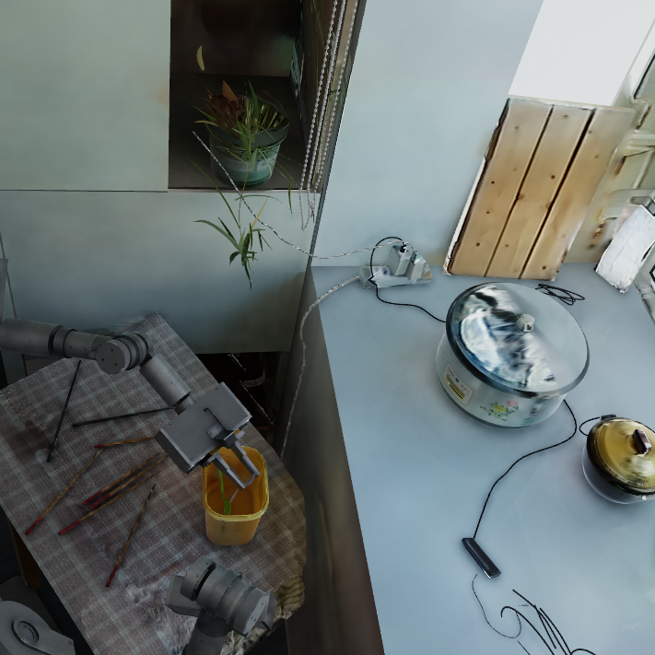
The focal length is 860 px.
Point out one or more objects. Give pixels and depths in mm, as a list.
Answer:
- power strip (415, 267): 1850 mm
- wooden boards (546, 176): 1768 mm
- yellow pot lid (625, 438): 1597 mm
- floral slow cooker (463, 377): 1630 mm
- glass pot lid (524, 339): 1621 mm
- potted plant (234, 133): 1589 mm

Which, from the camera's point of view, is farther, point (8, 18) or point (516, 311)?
point (516, 311)

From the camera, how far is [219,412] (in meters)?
1.51

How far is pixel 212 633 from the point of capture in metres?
1.11

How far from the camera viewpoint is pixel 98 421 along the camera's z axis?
5.829 feet

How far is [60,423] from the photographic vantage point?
1759 millimetres

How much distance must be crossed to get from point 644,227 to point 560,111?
42.3 cm

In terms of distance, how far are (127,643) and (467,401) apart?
75.8 cm

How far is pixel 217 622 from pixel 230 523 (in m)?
0.46

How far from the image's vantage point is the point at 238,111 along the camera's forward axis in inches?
61.99

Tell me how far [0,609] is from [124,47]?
0.91m

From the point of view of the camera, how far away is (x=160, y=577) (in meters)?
1.59

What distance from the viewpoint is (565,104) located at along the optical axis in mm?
1646

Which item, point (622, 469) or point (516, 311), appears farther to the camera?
point (516, 311)

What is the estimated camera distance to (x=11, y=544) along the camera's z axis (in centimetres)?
235.1

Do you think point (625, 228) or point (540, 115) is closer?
point (540, 115)

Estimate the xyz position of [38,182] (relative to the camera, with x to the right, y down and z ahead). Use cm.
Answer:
(-54.5, -27.3, 162.1)

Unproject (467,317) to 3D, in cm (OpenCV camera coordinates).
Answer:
(27.0, -2.0, 165.2)
